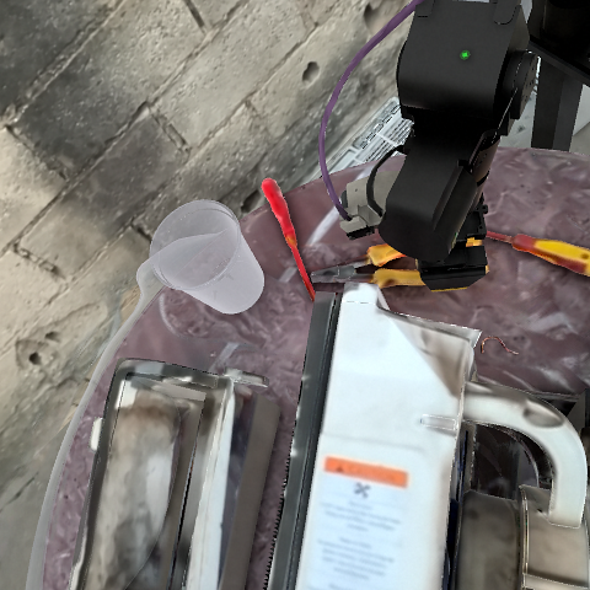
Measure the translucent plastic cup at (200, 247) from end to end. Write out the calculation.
Physical size ≈ 15.2 cm
Edges: (157, 227), (264, 278)
Apparent size = √((264 − 157)² + (278 − 227)²) = 119 px
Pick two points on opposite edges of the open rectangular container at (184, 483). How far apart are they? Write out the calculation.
Physical size ≈ 19.2 cm
Edges: (91, 470), (261, 494)
Apparent size = √((261 − 91)² + (494 − 470)²) = 172 px
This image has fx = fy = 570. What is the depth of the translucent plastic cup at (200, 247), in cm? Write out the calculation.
Distance from the camera = focal length × physical size ÷ apparent size = 570 × 15.2 ÷ 119 = 72.8 cm
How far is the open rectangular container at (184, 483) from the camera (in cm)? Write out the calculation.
Distance from the camera = focal length × physical size ÷ apparent size = 570 × 19.2 ÷ 172 = 63.6 cm
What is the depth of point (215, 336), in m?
0.754
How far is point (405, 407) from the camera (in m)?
0.340
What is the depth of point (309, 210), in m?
0.777
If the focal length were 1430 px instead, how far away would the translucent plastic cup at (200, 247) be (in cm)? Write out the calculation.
Distance from the camera = focal length × physical size ÷ apparent size = 1430 × 15.2 ÷ 119 = 182.7 cm
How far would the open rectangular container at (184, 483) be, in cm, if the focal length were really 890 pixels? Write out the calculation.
Distance from the camera = focal length × physical size ÷ apparent size = 890 × 19.2 ÷ 172 = 99.3 cm
